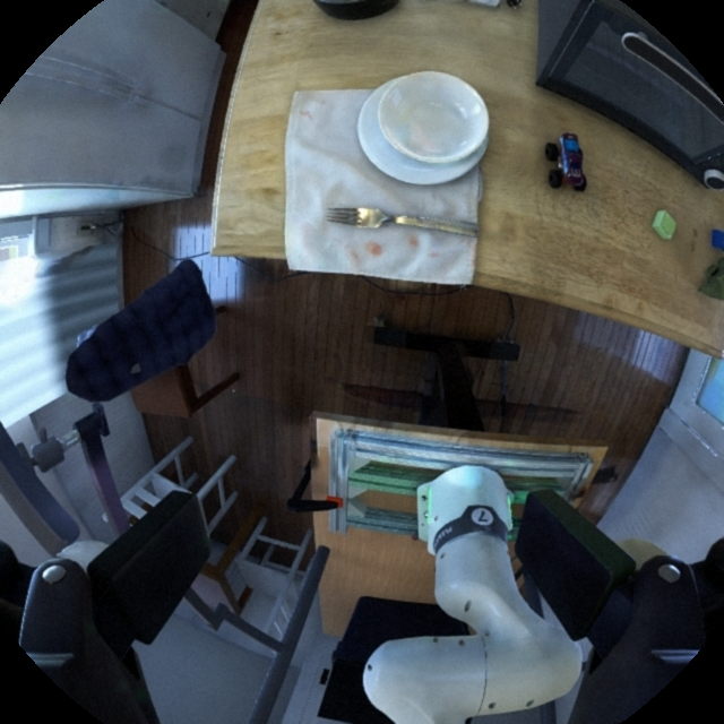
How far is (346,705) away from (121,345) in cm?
110.2

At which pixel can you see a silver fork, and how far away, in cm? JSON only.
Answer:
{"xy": [457, 226], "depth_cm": 36.2}

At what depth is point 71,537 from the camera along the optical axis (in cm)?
12.7

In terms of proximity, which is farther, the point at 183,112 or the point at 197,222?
the point at 197,222

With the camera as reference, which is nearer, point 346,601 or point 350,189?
point 350,189

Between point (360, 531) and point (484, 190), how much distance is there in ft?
2.39

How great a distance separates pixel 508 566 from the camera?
31.1 centimetres

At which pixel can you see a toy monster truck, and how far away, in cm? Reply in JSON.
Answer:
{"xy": [574, 174], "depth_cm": 27.2}

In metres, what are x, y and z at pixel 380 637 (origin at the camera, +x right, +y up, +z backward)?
(0.053, -0.783, -0.622)

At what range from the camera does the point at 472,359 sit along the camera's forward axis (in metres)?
1.34

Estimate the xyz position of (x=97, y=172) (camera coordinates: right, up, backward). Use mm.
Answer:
(-973, 698, -670)

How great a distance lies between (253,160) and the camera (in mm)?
383

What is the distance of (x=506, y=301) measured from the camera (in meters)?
1.22

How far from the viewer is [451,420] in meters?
0.63

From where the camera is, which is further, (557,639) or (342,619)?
(342,619)

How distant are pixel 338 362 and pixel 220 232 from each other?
1.06 metres

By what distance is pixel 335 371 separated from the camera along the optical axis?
148.7cm

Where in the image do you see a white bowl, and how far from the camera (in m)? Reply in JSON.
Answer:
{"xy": [424, 110], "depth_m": 0.310}

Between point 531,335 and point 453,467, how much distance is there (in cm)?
100.5

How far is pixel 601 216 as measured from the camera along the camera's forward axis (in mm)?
313
